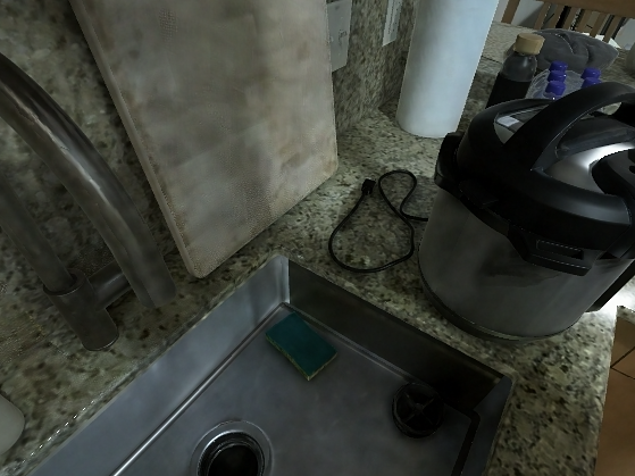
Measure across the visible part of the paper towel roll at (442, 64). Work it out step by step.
Real size ≈ 15.2 cm
Edges: (406, 58), (475, 71)
Apparent size = √((475 − 406)² + (71 − 58)²) = 70 px
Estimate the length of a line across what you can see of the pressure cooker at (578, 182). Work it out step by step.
Real size ≈ 15.7 cm
Edges: (563, 242), (605, 81)
Apparent size = √((605 − 563)² + (242 − 81)²) = 166 px
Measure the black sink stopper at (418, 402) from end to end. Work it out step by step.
Real size ≈ 8.2 cm
Edges: (418, 383), (418, 438)
Apparent size = 438 − 383 = 55 px
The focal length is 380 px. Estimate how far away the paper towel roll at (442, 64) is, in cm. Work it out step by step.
Depth = focal length × real size ÷ apparent size = 380 × 15.2 ÷ 70 = 82.5 cm
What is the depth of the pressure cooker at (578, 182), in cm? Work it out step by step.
Depth = focal length × real size ÷ apparent size = 380 × 15.7 ÷ 166 = 35.9 cm
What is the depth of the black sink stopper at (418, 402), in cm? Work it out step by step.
Depth = focal length × real size ÷ apparent size = 380 × 8.2 ÷ 55 = 56.7 cm
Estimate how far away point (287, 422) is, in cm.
57.6
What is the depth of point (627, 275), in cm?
43.1
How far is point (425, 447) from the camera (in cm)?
55.8
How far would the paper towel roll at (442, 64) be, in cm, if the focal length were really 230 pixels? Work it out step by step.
Depth = focal length × real size ÷ apparent size = 230 × 15.2 ÷ 70 = 49.9 cm
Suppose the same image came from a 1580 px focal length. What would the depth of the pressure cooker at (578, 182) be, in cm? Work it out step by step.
Depth = focal length × real size ÷ apparent size = 1580 × 15.7 ÷ 166 = 149.4 cm
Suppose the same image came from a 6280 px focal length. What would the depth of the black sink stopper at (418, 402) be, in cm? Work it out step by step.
Depth = focal length × real size ÷ apparent size = 6280 × 8.2 ÷ 55 = 936.3 cm
